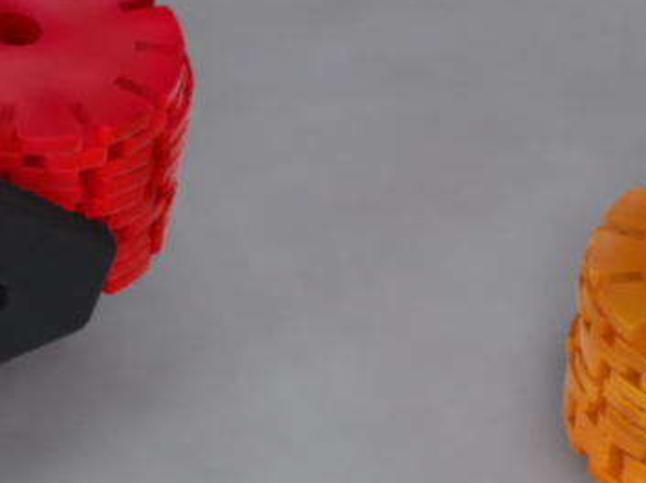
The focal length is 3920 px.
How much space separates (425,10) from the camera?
1.961 ft

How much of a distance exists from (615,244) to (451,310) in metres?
0.039

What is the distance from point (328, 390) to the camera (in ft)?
1.742

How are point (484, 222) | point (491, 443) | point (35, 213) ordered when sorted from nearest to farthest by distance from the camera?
point (35, 213)
point (491, 443)
point (484, 222)

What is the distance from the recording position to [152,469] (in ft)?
1.698

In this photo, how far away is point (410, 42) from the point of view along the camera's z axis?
0.591 m

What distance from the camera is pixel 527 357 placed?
1.766ft

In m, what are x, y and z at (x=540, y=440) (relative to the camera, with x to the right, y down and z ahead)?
(0.029, 0.027, 0.526)

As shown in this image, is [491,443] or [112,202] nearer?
[112,202]

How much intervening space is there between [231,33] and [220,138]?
0.083 ft

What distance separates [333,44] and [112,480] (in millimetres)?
100

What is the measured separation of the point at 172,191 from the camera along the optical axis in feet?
1.626

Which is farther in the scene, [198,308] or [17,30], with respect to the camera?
[198,308]

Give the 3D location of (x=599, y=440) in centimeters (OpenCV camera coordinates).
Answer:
(3.6, 2.6, 51.5)

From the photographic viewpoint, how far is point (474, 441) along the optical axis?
0.525 meters

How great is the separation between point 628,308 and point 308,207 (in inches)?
2.81

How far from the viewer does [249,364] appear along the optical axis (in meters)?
0.534

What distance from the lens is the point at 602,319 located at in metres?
0.506

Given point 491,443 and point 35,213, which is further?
point 491,443

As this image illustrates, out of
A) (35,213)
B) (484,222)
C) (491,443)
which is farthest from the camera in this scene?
(484,222)

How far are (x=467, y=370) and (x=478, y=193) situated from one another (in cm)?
3.8

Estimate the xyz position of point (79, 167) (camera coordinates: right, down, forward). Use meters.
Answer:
(-0.029, -0.009, 0.473)

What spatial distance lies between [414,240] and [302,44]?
0.155ft
